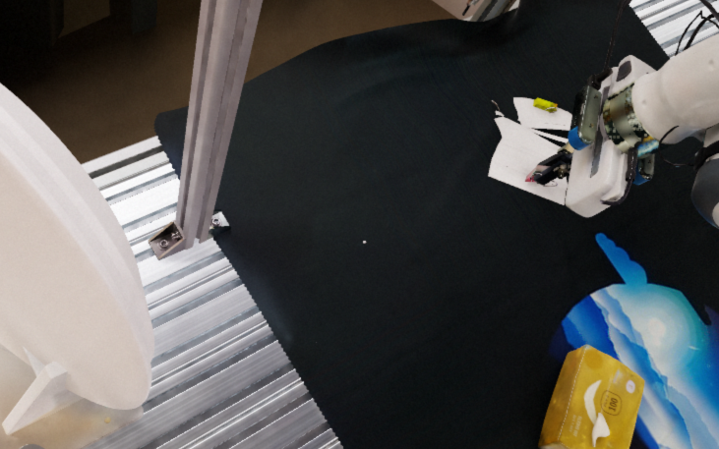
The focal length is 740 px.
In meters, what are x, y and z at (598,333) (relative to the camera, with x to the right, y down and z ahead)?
(0.321, 0.147, 1.000)

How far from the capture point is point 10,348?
0.716 meters

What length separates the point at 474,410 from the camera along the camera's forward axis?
35.70 inches

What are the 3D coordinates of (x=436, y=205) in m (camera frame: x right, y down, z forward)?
(0.104, -0.025, 1.009)

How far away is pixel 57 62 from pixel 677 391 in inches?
59.26

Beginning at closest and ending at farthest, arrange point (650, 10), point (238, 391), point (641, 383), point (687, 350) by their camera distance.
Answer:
point (238, 391), point (641, 383), point (687, 350), point (650, 10)

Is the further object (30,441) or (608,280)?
(608,280)

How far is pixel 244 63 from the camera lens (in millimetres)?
561

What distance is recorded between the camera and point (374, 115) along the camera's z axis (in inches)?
40.99

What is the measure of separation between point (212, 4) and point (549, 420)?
0.651m

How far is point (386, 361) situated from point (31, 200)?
1.790ft

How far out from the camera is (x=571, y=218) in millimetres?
1063

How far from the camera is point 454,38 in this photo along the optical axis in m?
1.103

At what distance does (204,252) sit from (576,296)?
0.503 meters

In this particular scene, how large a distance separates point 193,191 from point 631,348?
2.060 feet

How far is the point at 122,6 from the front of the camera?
187.4cm

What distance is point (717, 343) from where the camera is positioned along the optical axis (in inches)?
41.22

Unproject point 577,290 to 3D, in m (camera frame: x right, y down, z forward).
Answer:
(0.299, 0.090, 1.018)

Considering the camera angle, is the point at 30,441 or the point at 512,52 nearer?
the point at 30,441

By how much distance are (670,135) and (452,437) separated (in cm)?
43.1

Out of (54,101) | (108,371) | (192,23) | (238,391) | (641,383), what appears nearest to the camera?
(108,371)

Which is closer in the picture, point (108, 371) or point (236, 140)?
point (108, 371)

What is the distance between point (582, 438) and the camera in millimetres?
874
